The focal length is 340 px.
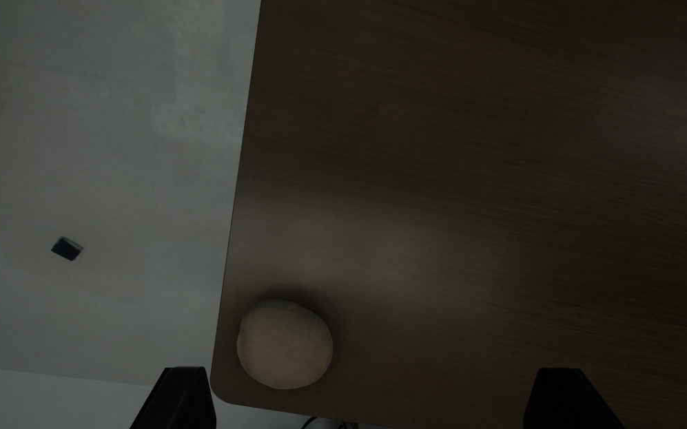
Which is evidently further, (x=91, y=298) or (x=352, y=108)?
(x=91, y=298)

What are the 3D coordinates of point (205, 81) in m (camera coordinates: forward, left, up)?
(0.839, 0.340, 0.328)

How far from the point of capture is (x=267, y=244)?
0.201 m

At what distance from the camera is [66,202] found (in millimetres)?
883

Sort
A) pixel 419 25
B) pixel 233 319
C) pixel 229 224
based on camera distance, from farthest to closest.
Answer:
1. pixel 229 224
2. pixel 233 319
3. pixel 419 25

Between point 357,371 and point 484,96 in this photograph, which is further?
point 357,371

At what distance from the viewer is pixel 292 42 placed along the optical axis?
179mm

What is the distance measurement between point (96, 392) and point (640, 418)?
125.8cm

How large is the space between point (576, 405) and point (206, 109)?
0.928 m

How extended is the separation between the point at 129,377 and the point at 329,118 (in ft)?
3.737

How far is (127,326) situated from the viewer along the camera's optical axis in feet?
3.141

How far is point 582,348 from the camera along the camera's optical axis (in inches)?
8.70

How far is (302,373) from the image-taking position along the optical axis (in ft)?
0.591

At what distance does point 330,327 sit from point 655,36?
0.805 ft

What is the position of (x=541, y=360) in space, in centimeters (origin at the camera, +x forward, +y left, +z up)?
(22.2, -12.9, -9.5)

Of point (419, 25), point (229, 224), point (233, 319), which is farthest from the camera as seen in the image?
point (229, 224)

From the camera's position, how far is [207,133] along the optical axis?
2.831 feet

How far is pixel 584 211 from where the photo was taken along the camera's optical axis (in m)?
0.203

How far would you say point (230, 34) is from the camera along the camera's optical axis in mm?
820

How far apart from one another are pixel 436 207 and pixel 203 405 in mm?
159

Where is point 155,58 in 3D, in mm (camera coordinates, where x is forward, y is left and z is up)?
(824, 456, 378)

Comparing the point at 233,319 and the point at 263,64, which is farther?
the point at 233,319

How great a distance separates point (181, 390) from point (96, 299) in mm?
1106
